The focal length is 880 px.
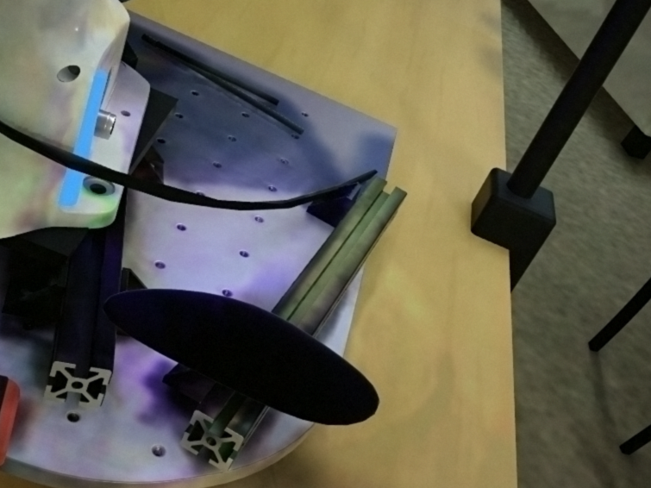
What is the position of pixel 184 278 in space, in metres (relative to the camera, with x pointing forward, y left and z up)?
(0.487, 0.078, -0.019)

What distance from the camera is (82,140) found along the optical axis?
412 millimetres

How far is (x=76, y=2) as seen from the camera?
15.01 inches

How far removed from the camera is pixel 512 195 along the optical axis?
65.6 centimetres

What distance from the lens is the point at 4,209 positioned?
40.8 cm

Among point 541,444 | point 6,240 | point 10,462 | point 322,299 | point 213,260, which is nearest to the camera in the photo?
point 10,462

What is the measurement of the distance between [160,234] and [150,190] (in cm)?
8.9

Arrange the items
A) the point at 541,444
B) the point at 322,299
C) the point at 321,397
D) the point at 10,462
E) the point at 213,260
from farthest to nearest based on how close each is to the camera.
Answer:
the point at 541,444 > the point at 213,260 > the point at 322,299 > the point at 321,397 > the point at 10,462

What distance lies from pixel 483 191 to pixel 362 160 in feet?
0.32

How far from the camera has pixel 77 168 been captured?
38.8 centimetres

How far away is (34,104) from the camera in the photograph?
1.270ft

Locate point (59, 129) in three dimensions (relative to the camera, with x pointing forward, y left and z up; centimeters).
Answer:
(40.1, 12.2, 5.2)

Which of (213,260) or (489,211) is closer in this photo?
(213,260)

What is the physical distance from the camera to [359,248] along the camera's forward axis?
0.53 m

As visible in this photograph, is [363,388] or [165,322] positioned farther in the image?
[363,388]

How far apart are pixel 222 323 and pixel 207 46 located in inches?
15.17

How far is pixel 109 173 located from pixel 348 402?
0.497ft

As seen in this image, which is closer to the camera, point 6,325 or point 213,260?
point 6,325

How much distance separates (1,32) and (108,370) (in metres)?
0.15

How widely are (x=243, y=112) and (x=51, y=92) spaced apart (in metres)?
0.28

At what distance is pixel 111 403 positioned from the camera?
1.316 ft

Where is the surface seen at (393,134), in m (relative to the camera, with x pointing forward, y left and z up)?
(0.722, -0.056, 0.090)

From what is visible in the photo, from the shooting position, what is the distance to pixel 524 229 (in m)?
0.66
